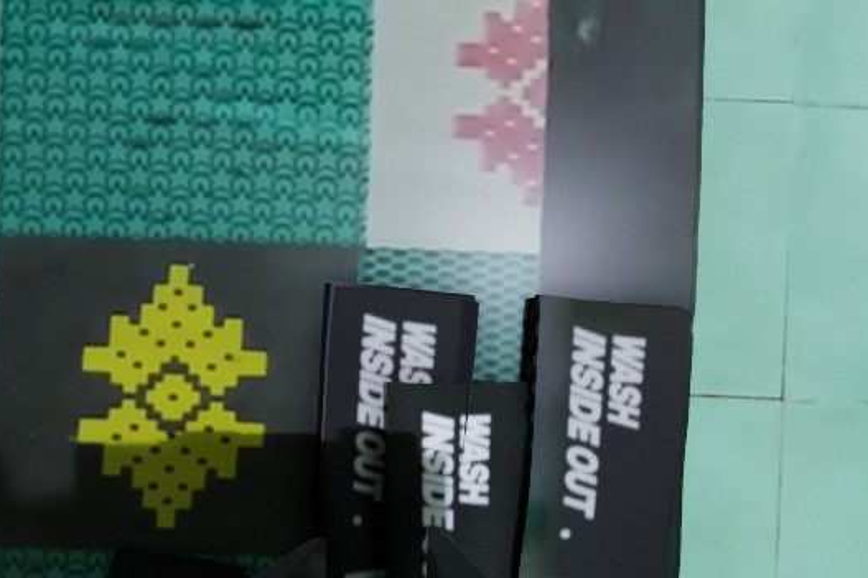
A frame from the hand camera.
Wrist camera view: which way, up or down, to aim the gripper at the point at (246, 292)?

up

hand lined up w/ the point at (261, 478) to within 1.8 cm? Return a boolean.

false

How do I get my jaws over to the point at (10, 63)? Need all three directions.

11.5 cm left; 13.2 cm up; 2.7 cm forward

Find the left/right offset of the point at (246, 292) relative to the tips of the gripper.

4.2 cm left

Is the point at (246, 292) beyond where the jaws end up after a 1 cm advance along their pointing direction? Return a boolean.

true

